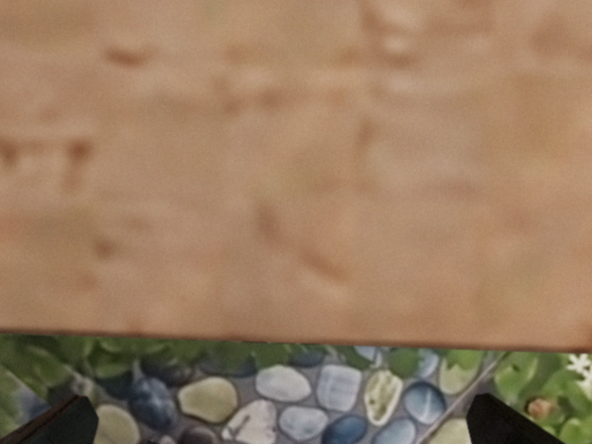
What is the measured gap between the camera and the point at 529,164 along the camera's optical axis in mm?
71

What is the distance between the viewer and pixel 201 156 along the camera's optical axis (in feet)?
0.235

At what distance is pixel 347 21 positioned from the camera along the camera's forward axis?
0.070 m

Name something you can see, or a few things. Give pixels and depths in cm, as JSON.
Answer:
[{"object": "tiny pinkish-beige debris", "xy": [537, 406], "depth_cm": 44.4}]

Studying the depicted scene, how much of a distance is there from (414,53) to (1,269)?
2.56 inches

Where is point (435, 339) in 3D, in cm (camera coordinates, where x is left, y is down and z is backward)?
(-2.0, 1.7, -7.4)

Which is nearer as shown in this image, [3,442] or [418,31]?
[418,31]

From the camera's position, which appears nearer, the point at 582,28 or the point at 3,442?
the point at 582,28

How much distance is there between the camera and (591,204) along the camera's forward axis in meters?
0.072

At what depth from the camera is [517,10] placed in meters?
0.070

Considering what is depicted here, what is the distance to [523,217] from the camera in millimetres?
72

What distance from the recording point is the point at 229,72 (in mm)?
71

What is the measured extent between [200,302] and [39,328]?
0.077 ft

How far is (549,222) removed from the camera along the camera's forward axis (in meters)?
0.072

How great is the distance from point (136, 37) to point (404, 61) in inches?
1.44

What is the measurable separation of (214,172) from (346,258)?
0.072ft

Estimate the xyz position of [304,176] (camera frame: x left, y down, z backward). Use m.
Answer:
(-0.001, -0.006, -0.072)
